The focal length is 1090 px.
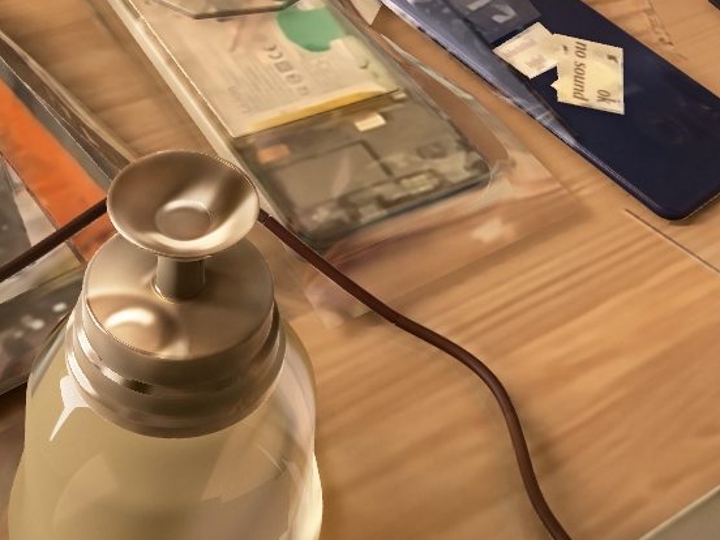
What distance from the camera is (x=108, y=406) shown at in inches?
7.96

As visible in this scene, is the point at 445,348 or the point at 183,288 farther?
the point at 445,348

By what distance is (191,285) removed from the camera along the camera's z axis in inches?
7.90

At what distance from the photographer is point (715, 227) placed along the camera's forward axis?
361 millimetres

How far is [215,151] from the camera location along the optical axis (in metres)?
0.352

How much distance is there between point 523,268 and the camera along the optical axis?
1.104ft

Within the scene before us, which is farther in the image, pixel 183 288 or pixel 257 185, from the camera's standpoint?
pixel 257 185

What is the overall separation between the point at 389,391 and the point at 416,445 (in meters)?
0.018

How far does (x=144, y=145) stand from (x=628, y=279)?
6.28 inches

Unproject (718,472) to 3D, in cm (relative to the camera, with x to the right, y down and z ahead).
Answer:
(9.8, 5.6, 29.6)

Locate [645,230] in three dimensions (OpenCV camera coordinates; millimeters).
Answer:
(94, -13, 355)

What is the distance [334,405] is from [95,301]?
10.7 centimetres

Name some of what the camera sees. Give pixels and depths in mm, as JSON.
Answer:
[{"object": "blue phone back cover", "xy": [616, 116], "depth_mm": 385}]

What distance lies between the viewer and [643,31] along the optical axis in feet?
1.412

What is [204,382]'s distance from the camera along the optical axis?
0.200 meters

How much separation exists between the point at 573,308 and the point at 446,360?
47 mm

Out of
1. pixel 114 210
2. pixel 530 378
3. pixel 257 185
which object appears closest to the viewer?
pixel 114 210

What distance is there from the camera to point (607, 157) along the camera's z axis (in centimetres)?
37.0
